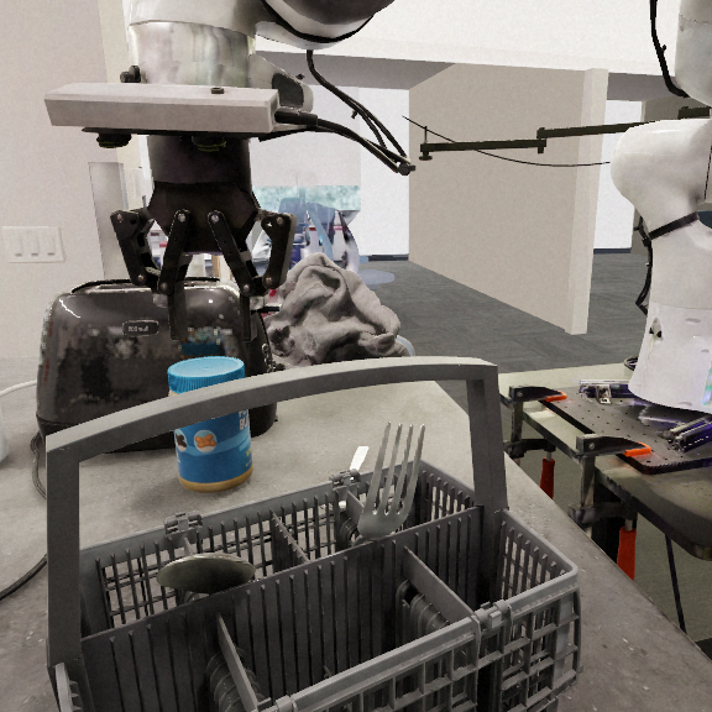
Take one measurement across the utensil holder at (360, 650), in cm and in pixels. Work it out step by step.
Physical size ≈ 23.2 cm
Edges: (47, 534), (539, 534)
Size in the image = 539 − 47 = 492 px
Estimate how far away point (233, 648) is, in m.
0.25
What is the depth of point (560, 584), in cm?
28.1
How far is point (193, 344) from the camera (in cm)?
67.5
